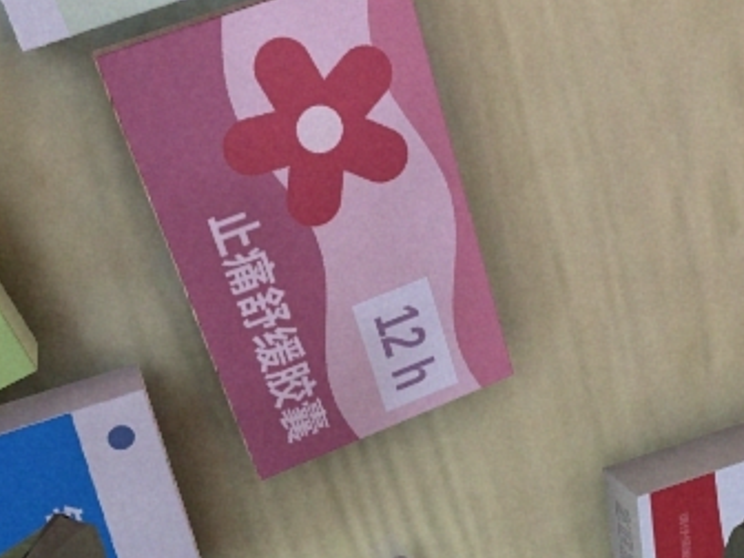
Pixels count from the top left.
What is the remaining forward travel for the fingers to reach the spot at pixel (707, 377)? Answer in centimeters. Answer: 12.2
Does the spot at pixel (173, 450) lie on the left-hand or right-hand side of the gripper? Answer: left
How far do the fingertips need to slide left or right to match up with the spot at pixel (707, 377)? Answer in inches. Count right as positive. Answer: 3.6
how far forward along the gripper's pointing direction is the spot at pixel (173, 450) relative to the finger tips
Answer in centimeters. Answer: 8.2
